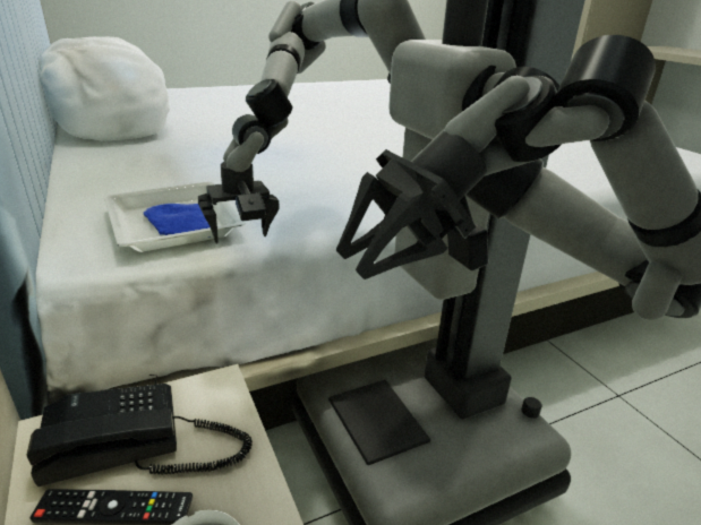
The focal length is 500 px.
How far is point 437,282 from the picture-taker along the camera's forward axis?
33.89 inches

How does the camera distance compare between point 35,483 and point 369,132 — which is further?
point 369,132

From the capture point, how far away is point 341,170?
1.447 metres

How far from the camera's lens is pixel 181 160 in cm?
147.9

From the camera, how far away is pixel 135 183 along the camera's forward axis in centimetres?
129.4

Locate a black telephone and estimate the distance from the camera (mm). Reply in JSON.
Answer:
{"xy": [162, 422], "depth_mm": 776}

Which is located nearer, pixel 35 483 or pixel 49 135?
pixel 35 483

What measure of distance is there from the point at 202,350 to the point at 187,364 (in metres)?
0.049

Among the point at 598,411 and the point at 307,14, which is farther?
the point at 598,411

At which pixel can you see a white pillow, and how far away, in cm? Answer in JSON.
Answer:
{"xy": [137, 104], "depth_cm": 154.3}

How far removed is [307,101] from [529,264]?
140.3 centimetres

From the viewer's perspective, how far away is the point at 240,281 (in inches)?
38.33

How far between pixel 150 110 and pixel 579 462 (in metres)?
1.596

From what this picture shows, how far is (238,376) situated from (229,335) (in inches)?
3.80

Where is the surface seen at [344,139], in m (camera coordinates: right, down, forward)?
(-0.020, -0.429, 1.737)

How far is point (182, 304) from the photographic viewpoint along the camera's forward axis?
0.949 meters

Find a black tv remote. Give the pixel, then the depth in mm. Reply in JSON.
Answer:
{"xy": [94, 514], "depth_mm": 673}

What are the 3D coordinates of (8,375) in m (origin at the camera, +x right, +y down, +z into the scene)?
(-0.555, 0.183, 0.804)

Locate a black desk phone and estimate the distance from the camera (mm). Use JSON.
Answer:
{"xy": [78, 455], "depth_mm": 724}

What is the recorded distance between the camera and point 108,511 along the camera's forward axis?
0.677m

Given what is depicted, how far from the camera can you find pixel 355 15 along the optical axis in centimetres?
82.2
